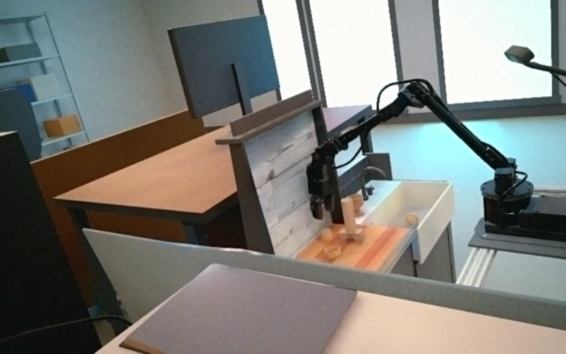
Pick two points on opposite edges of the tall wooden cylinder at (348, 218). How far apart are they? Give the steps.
Actual span ~ 9.6 cm
Edge pixels: (345, 197), (351, 233)
Span in the image = sqrt((351 - 345)**2 + (233 - 197)**2) = 36 px
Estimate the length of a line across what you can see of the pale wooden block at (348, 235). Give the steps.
Actual span ~ 6.5 cm
Edge pixels: (339, 235), (364, 235)
Span in the image = 364 - 339 = 25 px
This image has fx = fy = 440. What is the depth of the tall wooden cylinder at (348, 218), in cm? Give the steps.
Depth = focal length * actual span / span in the image = 440 * 9.6 / 36 = 117.3 cm
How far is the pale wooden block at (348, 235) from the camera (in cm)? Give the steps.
Depth = focal length * actual span / span in the image = 440 * 6.5 / 25 = 114.4 cm
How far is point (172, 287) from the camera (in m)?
1.047
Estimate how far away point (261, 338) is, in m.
0.586
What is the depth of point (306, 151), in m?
1.185
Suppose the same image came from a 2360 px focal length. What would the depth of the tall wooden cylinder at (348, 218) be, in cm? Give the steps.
Depth = focal length * actual span / span in the image = 2360 * 9.6 / 36 = 629.3 cm
